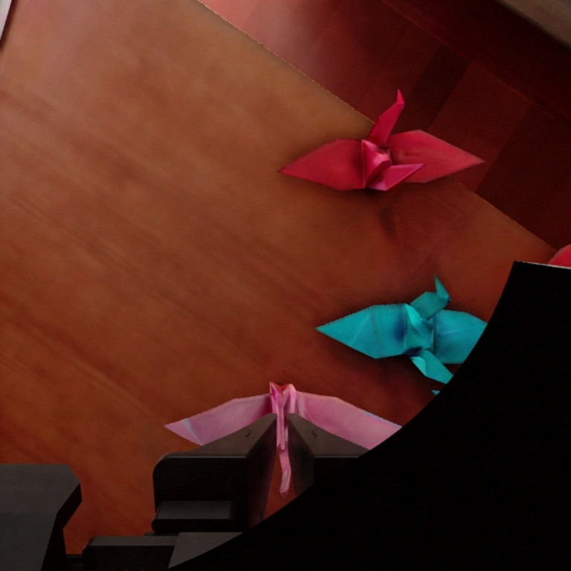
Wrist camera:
Q: The red origami crane at (321,163) is how far from the camera? Round it.
A: Approx. 24 cm
Q: How far off is the spot at (526,260) from whoever took this picture? Round it.
A: Approx. 26 cm
Q: How far from the camera would you say the spot at (26,410) is? Round it.
A: Approx. 27 cm
